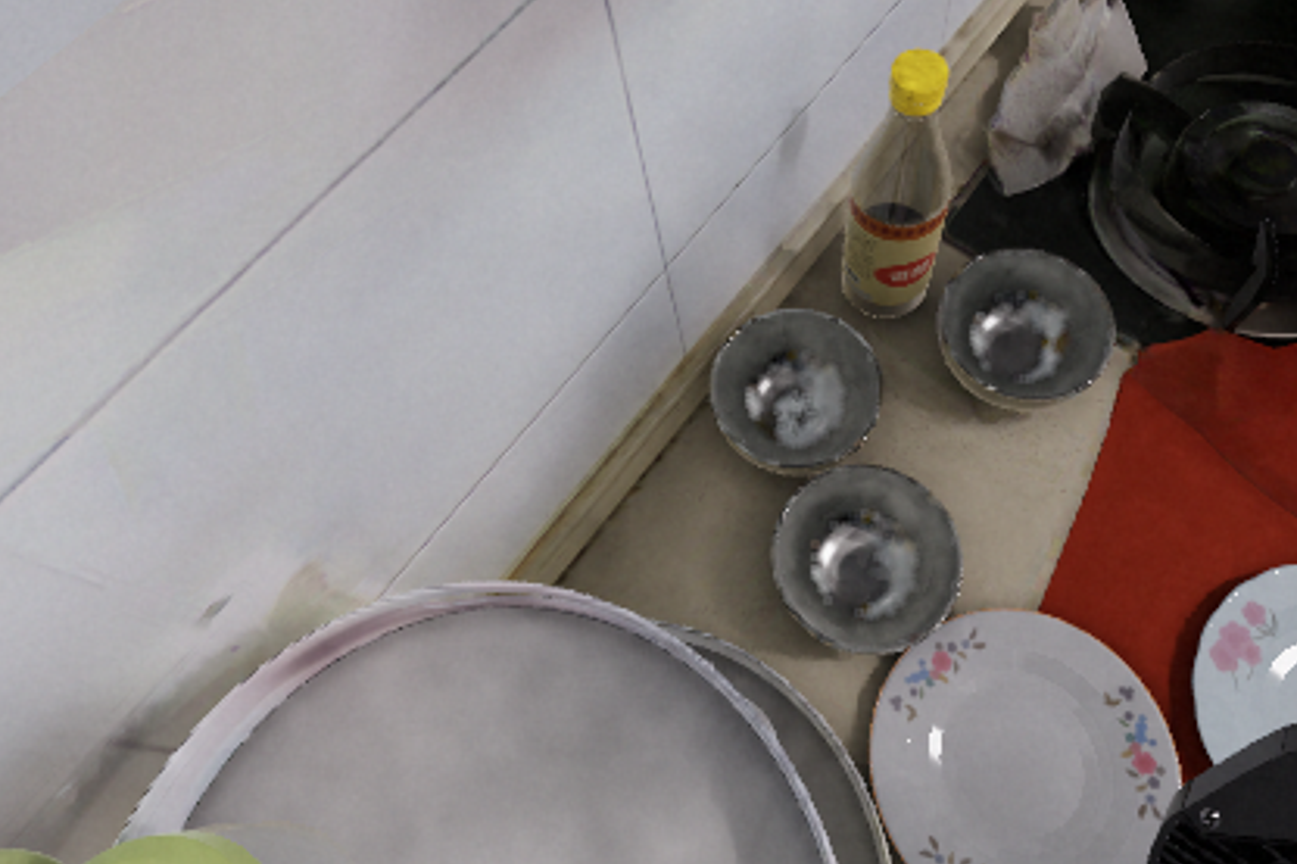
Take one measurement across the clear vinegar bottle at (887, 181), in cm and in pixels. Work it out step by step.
Real size ≈ 5.8 cm
Edges: (851, 178), (950, 187)
Apparent size = √((950 − 851)² + (187 − 178)²) = 99 px
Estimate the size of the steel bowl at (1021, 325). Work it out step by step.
Real size ≈ 11.1 cm
Edges: (939, 329), (1115, 329)
Apparent size = 1115 − 939 = 176 px
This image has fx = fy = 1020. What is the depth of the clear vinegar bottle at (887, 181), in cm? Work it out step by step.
Distance = focal length × real size ÷ apparent size = 1020 × 5.8 ÷ 99 = 59.8 cm
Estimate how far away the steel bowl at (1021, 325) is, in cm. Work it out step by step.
Distance = focal length × real size ÷ apparent size = 1020 × 11.1 ÷ 176 = 64.3 cm
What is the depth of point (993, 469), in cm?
67.4
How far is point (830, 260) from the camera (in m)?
0.76
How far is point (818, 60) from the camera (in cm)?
60.0
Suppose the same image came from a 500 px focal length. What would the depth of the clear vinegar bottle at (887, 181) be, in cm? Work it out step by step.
Distance = focal length × real size ÷ apparent size = 500 × 5.8 ÷ 99 = 29.3 cm
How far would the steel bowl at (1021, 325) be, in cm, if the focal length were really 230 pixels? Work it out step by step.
Distance = focal length × real size ÷ apparent size = 230 × 11.1 ÷ 176 = 14.5 cm
